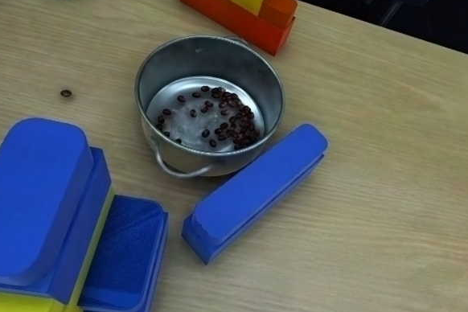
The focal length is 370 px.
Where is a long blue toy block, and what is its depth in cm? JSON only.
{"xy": [260, 192], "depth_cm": 26.3}
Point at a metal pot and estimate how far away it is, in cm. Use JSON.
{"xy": [192, 59], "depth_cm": 34.5}
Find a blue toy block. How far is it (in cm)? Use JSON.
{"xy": [51, 228], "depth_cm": 13.1}
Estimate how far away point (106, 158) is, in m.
0.306
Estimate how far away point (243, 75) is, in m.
0.360
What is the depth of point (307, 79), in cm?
41.1
